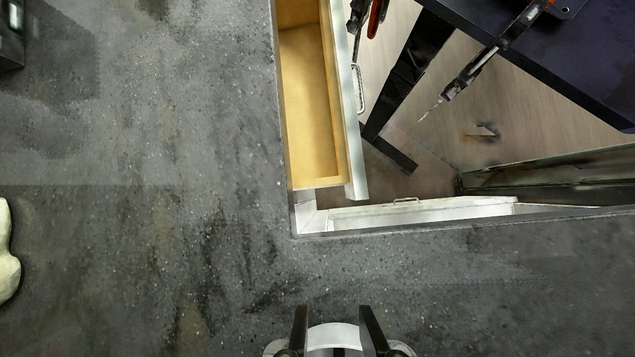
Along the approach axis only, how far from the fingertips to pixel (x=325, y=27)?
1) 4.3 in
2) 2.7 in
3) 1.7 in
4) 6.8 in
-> 4
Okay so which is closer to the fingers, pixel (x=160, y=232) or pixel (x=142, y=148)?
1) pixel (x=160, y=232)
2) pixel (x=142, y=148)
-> 1
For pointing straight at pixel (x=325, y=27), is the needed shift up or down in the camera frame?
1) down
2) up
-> 2
